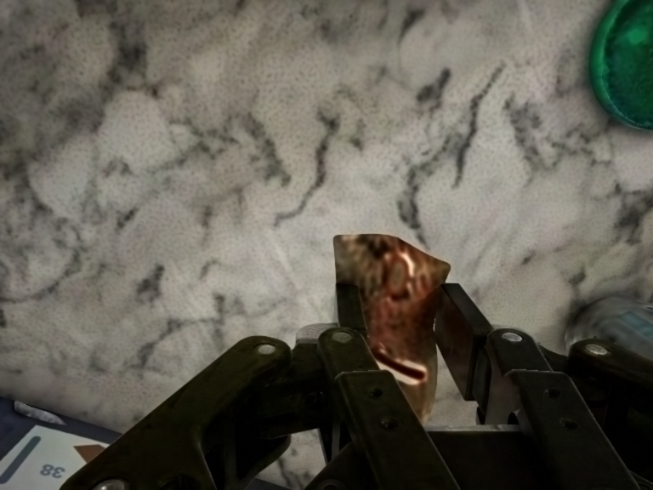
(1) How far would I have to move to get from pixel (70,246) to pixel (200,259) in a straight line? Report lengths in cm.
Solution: 8.3
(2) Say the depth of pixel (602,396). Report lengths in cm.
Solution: 11.7
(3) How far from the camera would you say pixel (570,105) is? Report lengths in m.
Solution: 0.310
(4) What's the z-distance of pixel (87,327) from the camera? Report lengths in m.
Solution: 0.342
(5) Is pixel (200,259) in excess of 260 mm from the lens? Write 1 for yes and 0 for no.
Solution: 1
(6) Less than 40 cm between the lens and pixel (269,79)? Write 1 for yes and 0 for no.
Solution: 1
